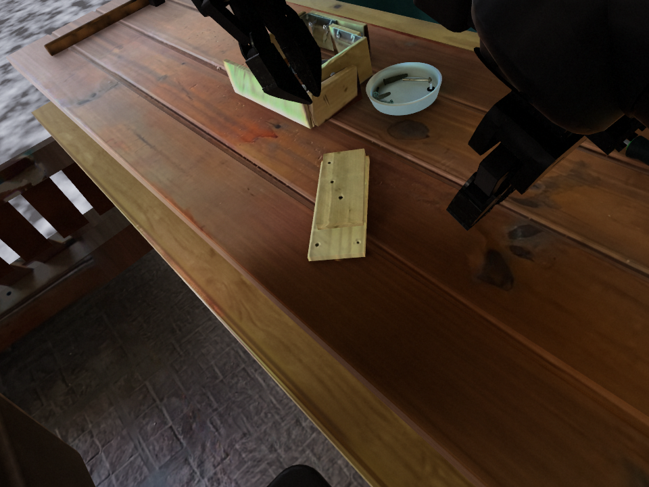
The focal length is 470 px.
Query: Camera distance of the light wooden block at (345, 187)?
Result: 540 millimeters.
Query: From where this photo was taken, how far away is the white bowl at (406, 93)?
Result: 652 millimeters.
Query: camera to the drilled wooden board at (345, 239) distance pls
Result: 500 millimeters.
